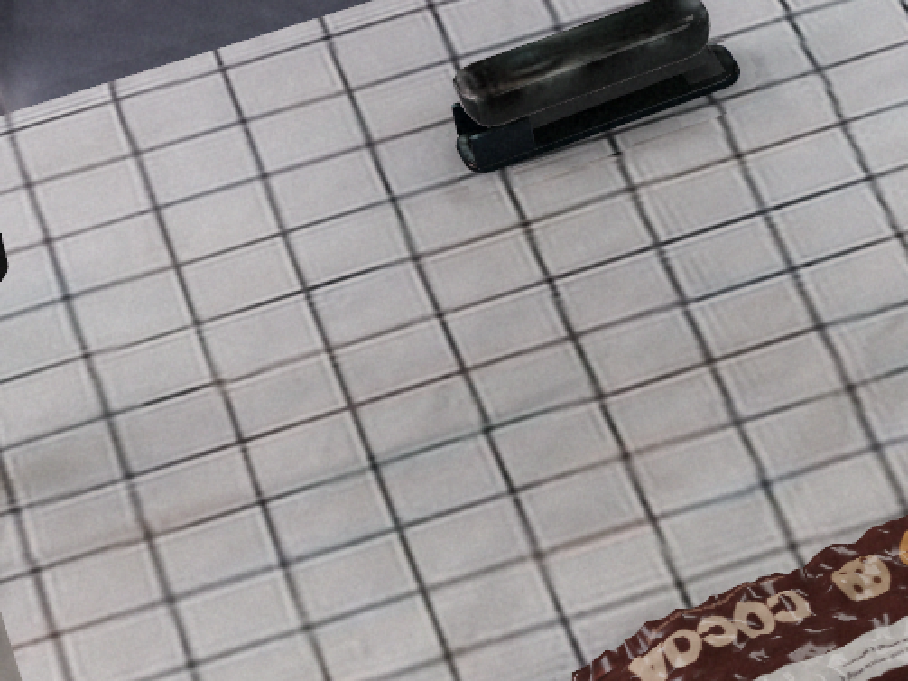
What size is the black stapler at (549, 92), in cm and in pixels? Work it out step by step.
Physical size ~ 11.5 cm
Edges: (454, 127), (709, 36)
Size in the image = sqrt((709 - 454)**2 + (127 - 36)**2) = 271 px
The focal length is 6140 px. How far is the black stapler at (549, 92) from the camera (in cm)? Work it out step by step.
Distance from the camera = focal length * physical size / size in the image = 6140 * 11.5 / 271 = 260.6 cm
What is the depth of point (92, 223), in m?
2.60
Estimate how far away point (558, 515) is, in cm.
244.5
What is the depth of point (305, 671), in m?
2.40
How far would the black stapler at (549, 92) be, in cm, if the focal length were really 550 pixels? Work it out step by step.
Distance from the camera = focal length * physical size / size in the image = 550 * 11.5 / 271 = 23.3 cm
